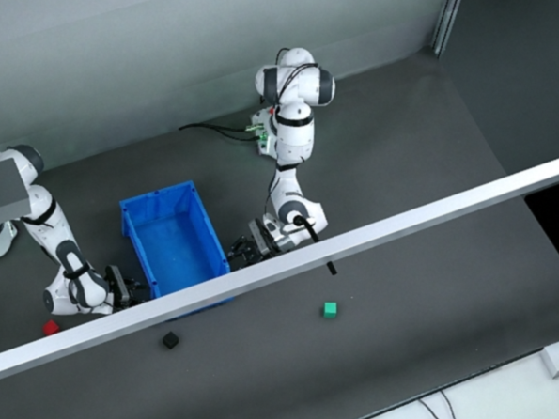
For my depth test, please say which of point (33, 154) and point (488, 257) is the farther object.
point (488, 257)
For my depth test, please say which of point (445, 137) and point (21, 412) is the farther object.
point (445, 137)
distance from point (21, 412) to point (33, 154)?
0.82 m
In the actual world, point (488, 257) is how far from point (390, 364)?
0.53 m
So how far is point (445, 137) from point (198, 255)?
0.99 m
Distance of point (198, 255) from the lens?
4.30 m
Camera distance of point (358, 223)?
4.43 m
